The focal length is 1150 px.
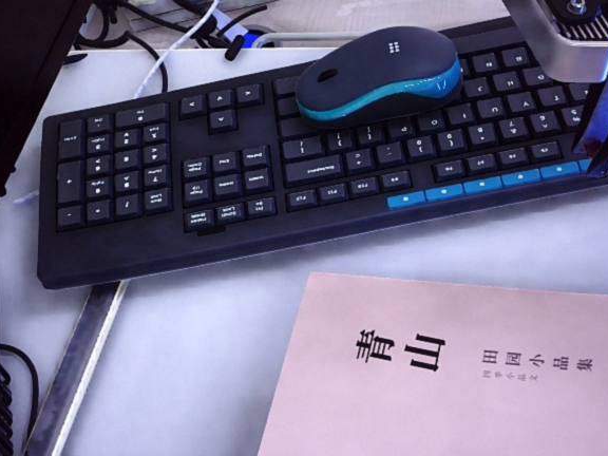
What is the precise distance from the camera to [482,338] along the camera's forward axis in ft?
1.784

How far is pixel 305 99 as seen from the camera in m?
0.711

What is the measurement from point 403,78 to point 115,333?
0.231m

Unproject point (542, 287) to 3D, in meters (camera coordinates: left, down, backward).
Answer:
(-0.135, 0.034, -0.650)

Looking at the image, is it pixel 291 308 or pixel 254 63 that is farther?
pixel 254 63

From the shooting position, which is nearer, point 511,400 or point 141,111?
point 511,400

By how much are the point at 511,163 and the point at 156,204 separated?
0.710 feet

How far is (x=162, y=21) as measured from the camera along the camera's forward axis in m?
0.904

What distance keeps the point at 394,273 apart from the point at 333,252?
42mm

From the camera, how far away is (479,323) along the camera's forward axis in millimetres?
549

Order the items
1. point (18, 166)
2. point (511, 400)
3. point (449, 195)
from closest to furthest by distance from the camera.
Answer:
point (511, 400), point (449, 195), point (18, 166)

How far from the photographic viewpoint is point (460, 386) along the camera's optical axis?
53.0 cm

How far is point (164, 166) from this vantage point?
725mm

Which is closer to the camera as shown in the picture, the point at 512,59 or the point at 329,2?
the point at 512,59

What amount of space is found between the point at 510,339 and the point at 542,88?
228 mm

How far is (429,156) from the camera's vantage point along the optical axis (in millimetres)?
694

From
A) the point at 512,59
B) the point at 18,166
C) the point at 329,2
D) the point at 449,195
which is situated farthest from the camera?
the point at 329,2

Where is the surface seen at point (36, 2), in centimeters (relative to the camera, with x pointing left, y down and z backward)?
(16.1, -13.6, -69.3)

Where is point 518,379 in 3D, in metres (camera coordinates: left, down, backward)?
(-0.098, 0.069, -0.526)

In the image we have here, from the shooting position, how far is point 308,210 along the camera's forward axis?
68.7 centimetres

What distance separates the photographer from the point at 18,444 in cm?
66.1

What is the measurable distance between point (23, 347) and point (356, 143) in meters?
0.240

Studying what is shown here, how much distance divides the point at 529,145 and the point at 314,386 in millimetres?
229
